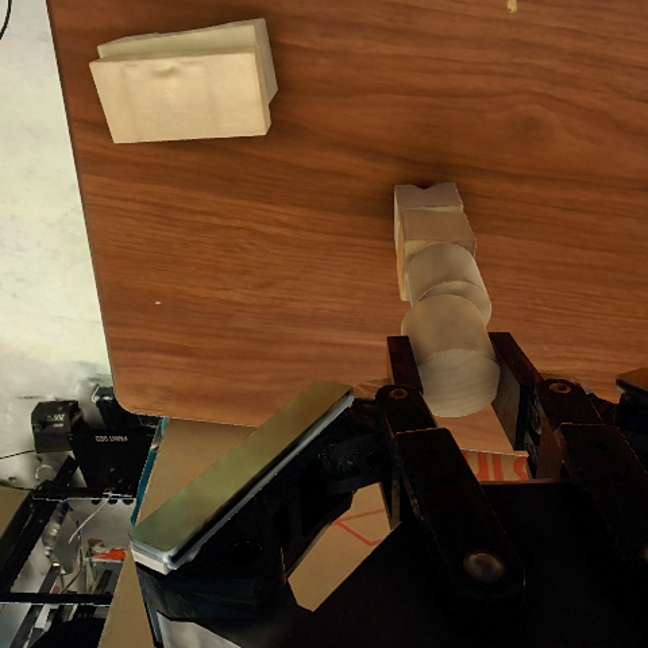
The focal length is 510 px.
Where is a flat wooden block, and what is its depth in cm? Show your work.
Pixel: (151, 84)
Edges: (100, 100), (265, 90)
Span in pixels = sqrt((265 - 100)^2 + (100 - 90)^2) = 165 px
Physical span ≈ 6.2 cm
Depth = focal length * physical span / span in pixels = 510 * 6.2 / 165 = 19.2 cm
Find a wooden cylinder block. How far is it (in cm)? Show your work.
Pixel: (439, 327)
Edges: (430, 296), (472, 412)
Span in pixels = sqrt((472 - 430)^2 + (412 - 296)^2) = 123 px
Physical span ≈ 4.0 cm
Depth = focal length * physical span / span in pixels = 510 * 4.0 / 123 = 16.6 cm
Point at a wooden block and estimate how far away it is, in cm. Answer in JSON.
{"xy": [429, 232], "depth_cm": 20.9}
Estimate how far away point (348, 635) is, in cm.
7.1
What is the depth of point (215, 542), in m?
0.084
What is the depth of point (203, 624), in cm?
7.9
